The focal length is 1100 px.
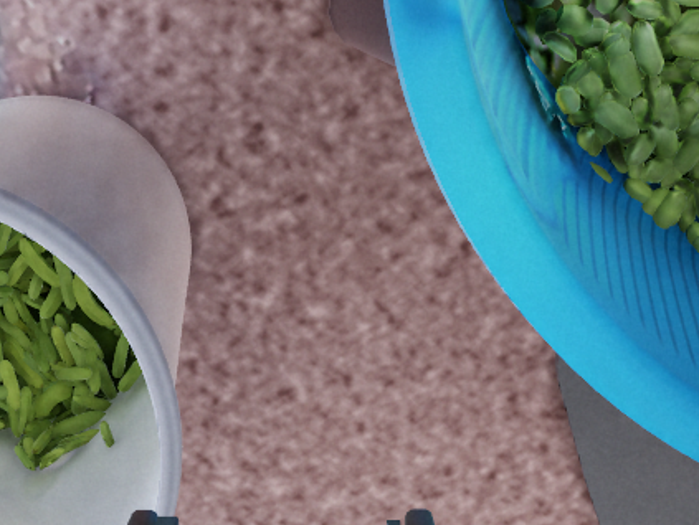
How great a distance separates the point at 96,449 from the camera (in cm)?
85.7

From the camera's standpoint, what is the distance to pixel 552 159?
1.303 feet

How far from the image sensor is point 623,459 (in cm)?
99.0

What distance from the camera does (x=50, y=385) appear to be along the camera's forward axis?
0.91 metres

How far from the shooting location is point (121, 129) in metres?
0.85

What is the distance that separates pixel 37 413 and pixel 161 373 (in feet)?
1.24

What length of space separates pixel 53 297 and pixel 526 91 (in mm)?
578

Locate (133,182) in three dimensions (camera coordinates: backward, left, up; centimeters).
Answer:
(-76.1, 15.0, 5.6)

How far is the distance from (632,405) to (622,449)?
0.67 metres

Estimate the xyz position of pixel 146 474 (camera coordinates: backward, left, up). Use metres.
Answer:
(-0.714, 0.133, -0.139)

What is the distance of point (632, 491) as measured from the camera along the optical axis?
1.00 metres

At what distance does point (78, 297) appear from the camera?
34.53 inches

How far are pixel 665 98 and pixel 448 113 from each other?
0.447 feet

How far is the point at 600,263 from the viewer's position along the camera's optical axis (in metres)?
0.37

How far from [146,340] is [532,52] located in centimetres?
25.6

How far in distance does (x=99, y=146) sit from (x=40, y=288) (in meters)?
0.17

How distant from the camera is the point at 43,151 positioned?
687 millimetres

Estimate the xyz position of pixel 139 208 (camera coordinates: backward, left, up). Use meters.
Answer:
(-0.730, 0.140, 0.036)
